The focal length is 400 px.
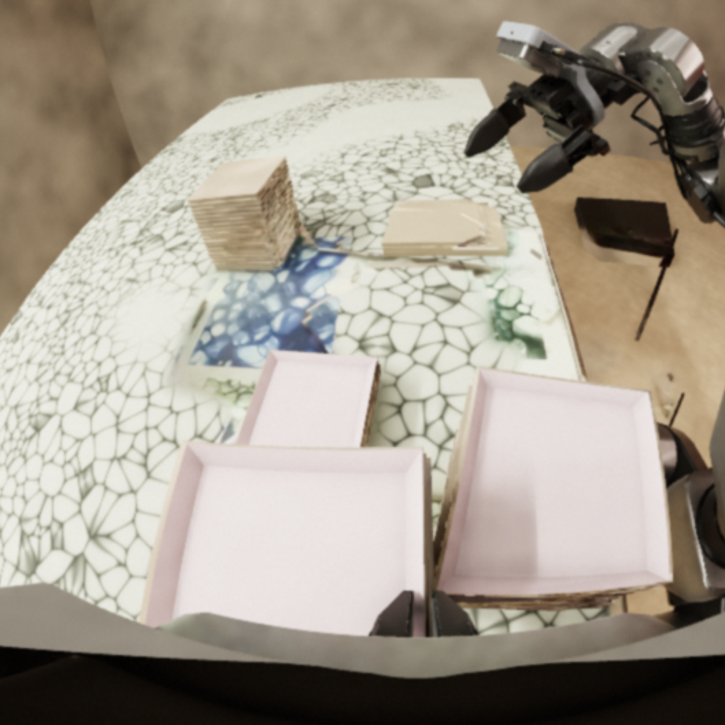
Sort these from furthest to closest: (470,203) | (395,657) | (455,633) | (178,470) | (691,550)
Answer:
(470,203), (691,550), (178,470), (455,633), (395,657)

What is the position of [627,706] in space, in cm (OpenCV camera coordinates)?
(1.0, 1.5, 1.0)

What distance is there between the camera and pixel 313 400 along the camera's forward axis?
1.117 feet

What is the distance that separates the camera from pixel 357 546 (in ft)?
0.419

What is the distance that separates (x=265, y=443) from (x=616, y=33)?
17.92 inches

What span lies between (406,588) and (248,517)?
0.062 meters

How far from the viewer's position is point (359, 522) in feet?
0.436

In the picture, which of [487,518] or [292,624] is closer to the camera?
[292,624]

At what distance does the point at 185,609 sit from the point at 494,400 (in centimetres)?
16.9

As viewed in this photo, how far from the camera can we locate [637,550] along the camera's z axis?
13.2cm

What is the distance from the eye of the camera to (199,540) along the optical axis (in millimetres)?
136

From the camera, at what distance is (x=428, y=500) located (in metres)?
0.138

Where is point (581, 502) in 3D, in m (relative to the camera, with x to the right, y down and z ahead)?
(0.095, 0.065, 0.153)

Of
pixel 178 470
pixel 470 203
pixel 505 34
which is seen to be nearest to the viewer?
pixel 178 470

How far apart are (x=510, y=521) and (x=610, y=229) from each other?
1.884 meters

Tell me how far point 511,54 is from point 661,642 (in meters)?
0.332

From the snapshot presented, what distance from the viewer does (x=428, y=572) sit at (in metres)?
0.117

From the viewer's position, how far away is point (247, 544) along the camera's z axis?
0.133 m

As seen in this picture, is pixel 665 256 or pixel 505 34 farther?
pixel 665 256

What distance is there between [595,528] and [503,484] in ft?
0.153

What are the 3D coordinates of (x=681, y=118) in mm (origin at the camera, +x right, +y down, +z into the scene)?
(259, -200, 212)

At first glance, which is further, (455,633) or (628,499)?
(628,499)

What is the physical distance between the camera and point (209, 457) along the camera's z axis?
0.155 metres
